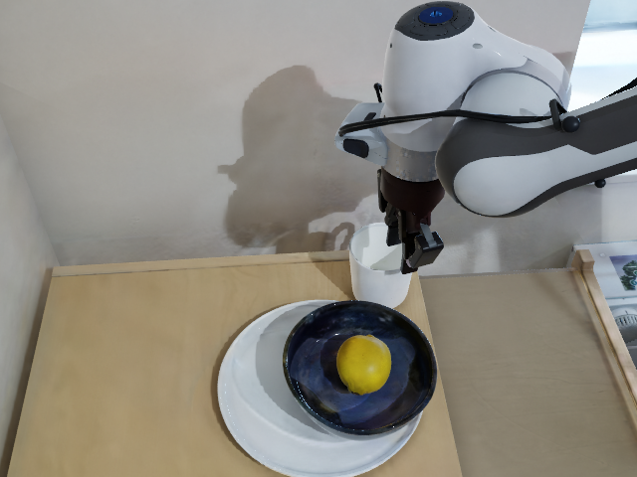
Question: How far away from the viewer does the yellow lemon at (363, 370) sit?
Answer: Roughly 89.3 centimeters

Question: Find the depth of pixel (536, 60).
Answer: Roughly 68.6 centimeters

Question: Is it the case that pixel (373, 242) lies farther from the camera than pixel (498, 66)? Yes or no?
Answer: Yes

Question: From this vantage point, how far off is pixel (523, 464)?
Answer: Roughly 93.6 centimeters

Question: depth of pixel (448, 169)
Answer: Roughly 65.0 centimeters

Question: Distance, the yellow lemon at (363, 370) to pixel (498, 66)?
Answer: Roughly 39.5 centimeters

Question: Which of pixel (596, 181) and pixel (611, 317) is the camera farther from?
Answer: Pixel (611, 317)

